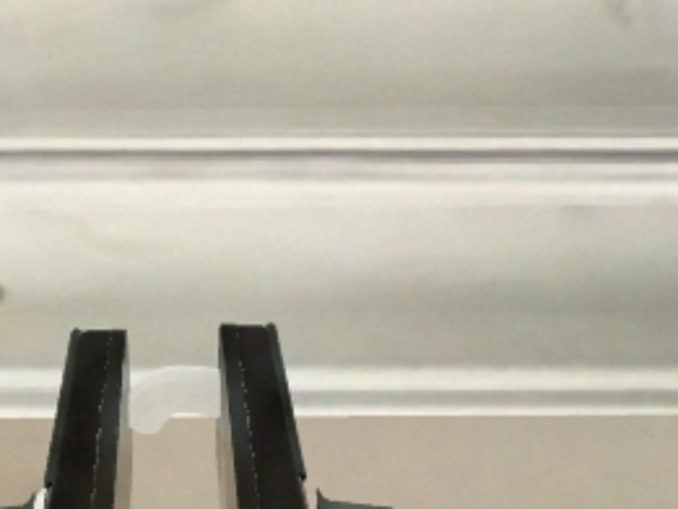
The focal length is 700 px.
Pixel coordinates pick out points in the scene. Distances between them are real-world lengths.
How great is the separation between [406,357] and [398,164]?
4.2cm

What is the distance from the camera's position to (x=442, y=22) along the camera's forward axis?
120mm

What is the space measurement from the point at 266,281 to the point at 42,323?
0.044m

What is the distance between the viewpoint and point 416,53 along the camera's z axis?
12.2 cm

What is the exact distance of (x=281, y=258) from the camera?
0.443 feet

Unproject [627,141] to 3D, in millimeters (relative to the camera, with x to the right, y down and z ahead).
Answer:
(40, -16, 118)

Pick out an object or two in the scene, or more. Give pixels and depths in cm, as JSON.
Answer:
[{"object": "white curved tube", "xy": [149, 398], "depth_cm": 8.2}]

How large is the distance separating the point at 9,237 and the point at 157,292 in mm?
30

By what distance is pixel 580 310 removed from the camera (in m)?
0.155

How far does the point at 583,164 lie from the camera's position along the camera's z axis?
11.2cm

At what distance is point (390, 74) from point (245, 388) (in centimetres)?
6.8

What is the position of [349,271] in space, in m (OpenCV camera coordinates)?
(0.001, 0.004, 0.140)

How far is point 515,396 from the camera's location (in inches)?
5.21

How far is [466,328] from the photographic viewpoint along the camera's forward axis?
144 mm

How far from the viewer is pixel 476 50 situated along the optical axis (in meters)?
0.124
